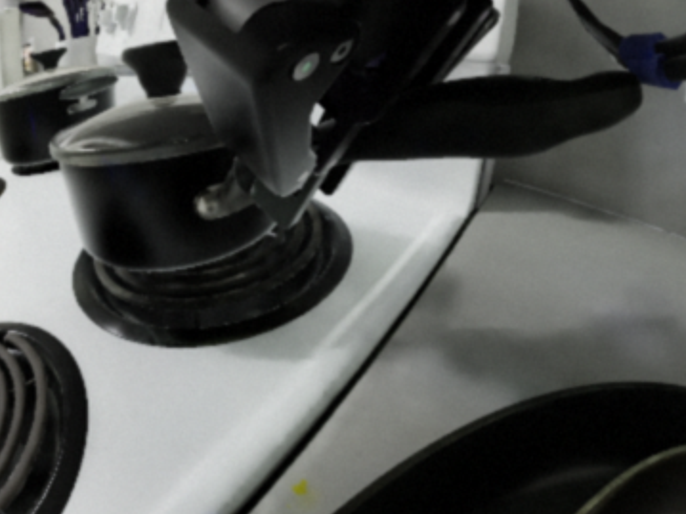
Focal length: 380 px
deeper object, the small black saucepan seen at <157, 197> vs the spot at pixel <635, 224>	The spot at pixel <635, 224>.
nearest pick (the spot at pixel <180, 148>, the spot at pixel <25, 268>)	The spot at pixel <180, 148>.
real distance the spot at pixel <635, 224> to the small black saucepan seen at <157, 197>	476 mm.
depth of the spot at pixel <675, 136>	294 mm.
